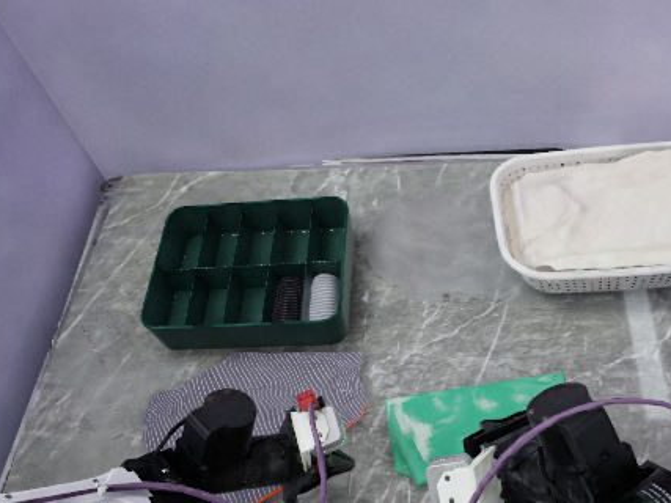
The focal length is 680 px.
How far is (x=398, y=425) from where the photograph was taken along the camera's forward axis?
929mm

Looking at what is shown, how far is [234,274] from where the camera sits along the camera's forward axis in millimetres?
1079

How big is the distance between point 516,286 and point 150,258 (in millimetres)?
626

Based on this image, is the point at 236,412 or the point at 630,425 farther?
the point at 630,425

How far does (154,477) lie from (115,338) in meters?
0.462

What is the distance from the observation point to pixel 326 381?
0.996 m

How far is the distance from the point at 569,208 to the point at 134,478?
27.65 inches

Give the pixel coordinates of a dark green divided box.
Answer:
(212, 255)

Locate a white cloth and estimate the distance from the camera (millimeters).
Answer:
[613,212], 995 millimeters

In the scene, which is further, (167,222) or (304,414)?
(167,222)

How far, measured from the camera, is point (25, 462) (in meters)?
1.007

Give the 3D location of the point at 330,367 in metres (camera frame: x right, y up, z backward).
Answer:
(-0.007, -0.171, -1.008)

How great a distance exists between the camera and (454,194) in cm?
117.3

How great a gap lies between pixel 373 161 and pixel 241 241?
31.3 centimetres

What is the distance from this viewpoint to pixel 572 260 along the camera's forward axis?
93.8 centimetres

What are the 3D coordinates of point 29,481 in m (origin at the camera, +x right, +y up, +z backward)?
(-0.439, -0.330, -0.989)

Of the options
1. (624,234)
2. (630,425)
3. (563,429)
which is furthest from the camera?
(624,234)

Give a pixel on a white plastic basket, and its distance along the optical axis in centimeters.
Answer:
[498, 175], 107.3 centimeters

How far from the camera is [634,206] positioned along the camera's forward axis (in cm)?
99.6

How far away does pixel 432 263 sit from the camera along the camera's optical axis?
1.095 meters
